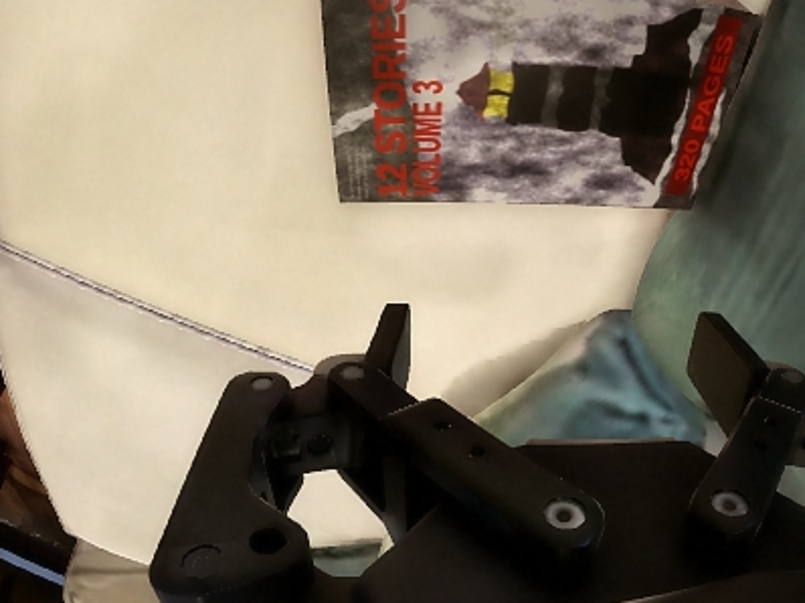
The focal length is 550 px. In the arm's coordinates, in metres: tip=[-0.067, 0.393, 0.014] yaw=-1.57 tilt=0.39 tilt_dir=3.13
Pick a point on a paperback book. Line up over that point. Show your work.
Paperback book: at (601, 49)
Where the gripper would land: (531, 163)
Error right in the picture ≈ 0.023 m
Error up in the picture ≈ 0.055 m
Picture right, in the arm's axes = (cos(yaw), sin(yaw)) = (cos(-1.57), sin(-1.57)) = (0.001, -1.000)
Picture up, in the arm's axes = (-sin(yaw), cos(yaw)) = (1.000, 0.001)
Move = error right × picture right + error up × picture up = 0.023 × (0.001, -1.000) + 0.055 × (1.000, 0.001) = (0.055, -0.023) m
Target = tip + move = (-0.067, 0.393) + (0.055, -0.023) = (-0.012, 0.370) m
Distance to move = √(0.055² + (-0.023)²) = 0.060 m
Already lined up (within 0.02 m)? 0.060 ≥ 0.02, so no
